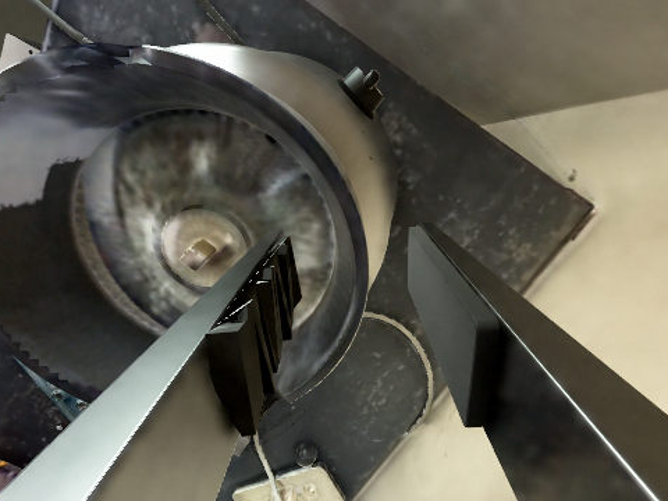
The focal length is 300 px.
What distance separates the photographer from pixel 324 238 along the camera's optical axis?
0.112m

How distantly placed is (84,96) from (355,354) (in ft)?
0.939

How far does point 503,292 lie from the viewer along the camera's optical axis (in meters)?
0.043

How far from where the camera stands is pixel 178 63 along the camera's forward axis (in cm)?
6.9

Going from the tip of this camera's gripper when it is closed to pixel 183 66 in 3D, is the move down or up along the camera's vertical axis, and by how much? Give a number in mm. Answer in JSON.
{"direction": "up", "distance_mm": 43}

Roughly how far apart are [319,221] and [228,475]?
40.4 centimetres

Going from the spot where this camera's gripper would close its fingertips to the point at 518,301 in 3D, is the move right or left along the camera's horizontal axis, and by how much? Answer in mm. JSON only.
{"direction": "right", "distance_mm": 21}

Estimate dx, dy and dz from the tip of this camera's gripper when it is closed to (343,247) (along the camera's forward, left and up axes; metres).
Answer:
(0.007, 0.003, 0.004)

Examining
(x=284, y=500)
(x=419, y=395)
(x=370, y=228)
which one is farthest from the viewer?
(x=284, y=500)

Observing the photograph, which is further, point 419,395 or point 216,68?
point 419,395

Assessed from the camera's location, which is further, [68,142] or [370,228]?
[370,228]

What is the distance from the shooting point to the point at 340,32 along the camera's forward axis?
21.6 cm

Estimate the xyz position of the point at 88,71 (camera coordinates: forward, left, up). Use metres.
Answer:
(0.072, 0.054, 0.040)

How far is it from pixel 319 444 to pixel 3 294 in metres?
0.344

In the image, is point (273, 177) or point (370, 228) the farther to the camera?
point (370, 228)

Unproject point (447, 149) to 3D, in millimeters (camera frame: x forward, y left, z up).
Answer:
(239, -94, 83)

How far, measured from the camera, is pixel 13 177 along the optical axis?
0.090 metres

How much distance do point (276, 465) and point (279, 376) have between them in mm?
337

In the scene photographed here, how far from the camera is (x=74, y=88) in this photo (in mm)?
77

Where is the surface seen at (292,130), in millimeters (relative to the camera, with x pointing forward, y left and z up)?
(72, 9, 29)

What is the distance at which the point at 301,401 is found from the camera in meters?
0.335

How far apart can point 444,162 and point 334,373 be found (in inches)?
9.33

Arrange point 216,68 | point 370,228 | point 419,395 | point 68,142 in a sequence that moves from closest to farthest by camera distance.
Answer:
point 216,68
point 68,142
point 370,228
point 419,395

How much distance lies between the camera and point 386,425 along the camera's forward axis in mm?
339

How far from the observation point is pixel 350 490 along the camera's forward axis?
1.224ft

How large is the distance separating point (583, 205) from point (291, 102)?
0.898ft

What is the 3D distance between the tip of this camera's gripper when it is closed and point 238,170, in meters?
0.051
